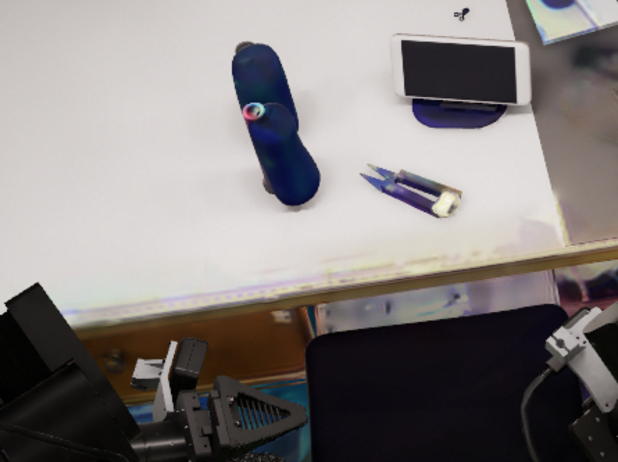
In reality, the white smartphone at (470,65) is 0.2 feet wide.
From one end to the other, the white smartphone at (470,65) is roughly 0.4 feet.
